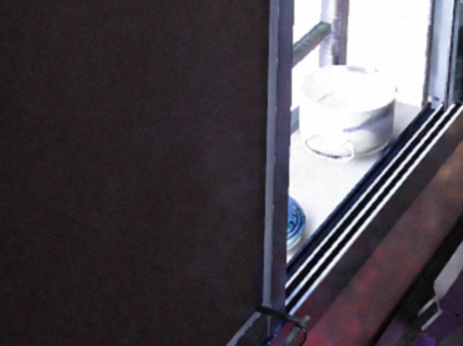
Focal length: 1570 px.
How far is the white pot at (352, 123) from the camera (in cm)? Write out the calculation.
True span: about 15.8 cm
Edges: (299, 113), (394, 113)
Apparent span = 394 - 299 = 95 px
Distance = focal length * true span / apparent span = 1570 * 15.8 / 95 = 261.1 cm
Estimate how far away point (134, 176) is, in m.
1.660
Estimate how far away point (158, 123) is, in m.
1.683
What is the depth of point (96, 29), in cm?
151.9
